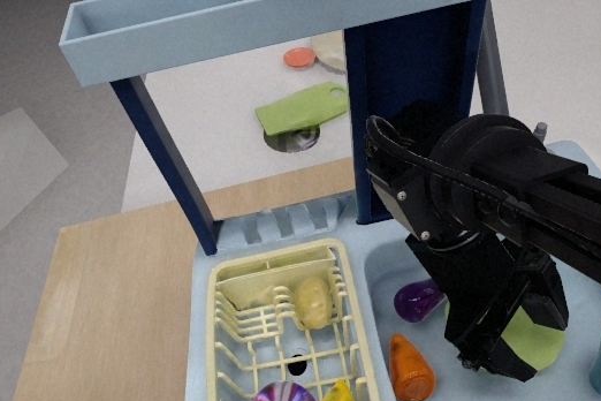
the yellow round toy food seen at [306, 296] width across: 3 cm
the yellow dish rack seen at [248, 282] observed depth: 38 cm
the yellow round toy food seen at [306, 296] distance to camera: 36 cm
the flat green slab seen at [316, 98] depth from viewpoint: 72 cm
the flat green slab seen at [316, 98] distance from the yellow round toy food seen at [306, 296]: 44 cm
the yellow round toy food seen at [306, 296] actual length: 4 cm
